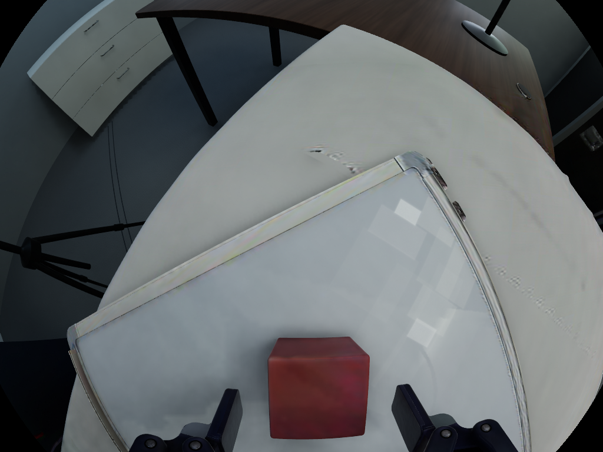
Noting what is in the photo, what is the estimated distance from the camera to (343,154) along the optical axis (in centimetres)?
19.7

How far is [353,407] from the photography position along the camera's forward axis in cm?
9.1

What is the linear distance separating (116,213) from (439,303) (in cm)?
137.2

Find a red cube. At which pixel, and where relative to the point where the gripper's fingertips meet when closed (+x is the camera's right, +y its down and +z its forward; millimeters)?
(308,372), offset (-6, -26, -17)

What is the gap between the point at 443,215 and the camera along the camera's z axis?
0.555ft

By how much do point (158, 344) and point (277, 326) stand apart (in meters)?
0.098

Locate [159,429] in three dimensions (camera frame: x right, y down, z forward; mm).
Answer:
(-122, 175, 121)

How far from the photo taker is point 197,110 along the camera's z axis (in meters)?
1.137

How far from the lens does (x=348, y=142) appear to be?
0.201 meters

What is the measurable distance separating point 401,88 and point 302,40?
1598 mm

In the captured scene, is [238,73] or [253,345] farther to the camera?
[238,73]

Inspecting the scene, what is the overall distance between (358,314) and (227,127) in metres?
0.201

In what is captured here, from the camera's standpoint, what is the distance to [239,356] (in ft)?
0.469

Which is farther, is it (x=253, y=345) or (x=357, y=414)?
(x=253, y=345)

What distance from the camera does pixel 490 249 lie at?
0.174 m

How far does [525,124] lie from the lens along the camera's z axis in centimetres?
25.7

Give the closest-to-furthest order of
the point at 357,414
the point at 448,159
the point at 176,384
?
1. the point at 357,414
2. the point at 176,384
3. the point at 448,159

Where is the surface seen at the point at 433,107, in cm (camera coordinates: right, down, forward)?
(15.1, -13.5, 21.6)
